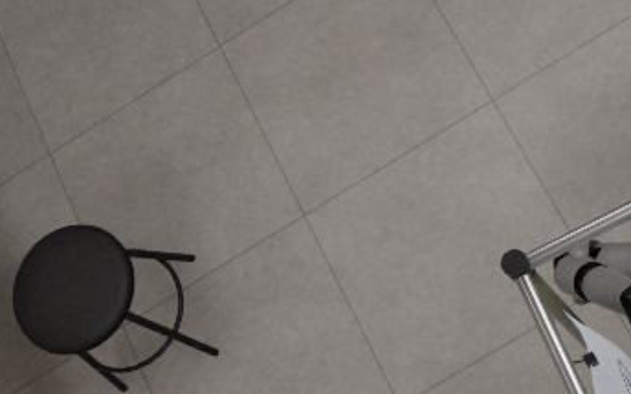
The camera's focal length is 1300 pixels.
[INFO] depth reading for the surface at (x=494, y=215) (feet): 11
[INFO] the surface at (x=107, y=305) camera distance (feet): 10
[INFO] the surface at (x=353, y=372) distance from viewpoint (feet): 11
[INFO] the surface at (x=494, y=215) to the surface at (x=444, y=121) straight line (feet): 1
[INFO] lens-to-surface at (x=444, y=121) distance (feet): 11
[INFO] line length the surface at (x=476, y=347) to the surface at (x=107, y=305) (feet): 3
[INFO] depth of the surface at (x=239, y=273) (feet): 12
